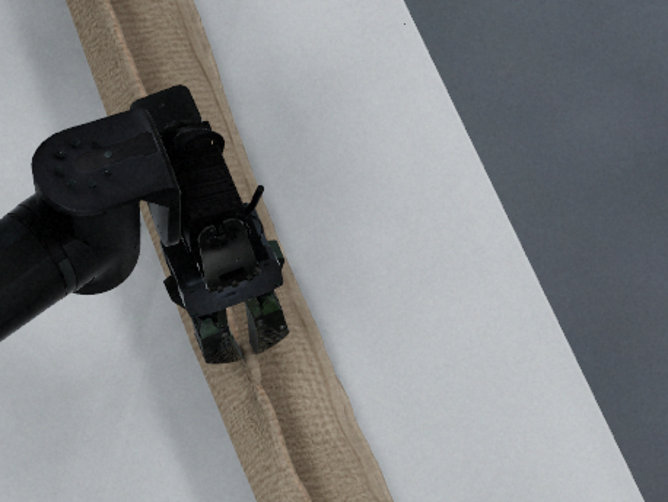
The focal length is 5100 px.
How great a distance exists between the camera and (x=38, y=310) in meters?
3.743

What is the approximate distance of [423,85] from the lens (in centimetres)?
428.1

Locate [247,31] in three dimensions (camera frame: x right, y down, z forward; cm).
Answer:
(-7.3, -18.5, 430.6)

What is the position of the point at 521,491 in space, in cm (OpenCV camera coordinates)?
(14.9, 19.1, 406.2)

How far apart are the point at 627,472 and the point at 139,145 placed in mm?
570

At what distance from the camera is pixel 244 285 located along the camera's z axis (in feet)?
12.744

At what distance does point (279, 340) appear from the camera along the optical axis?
399.8 centimetres

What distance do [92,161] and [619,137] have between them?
159.3cm

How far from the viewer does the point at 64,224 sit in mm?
3724

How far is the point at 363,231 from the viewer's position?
419.6cm

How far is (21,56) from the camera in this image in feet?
14.054

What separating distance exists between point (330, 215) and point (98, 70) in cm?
22.6

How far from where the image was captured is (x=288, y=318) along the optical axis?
413.1 cm

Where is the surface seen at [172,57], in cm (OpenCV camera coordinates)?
(-13.5, -16.2, 427.5)

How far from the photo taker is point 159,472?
4060mm
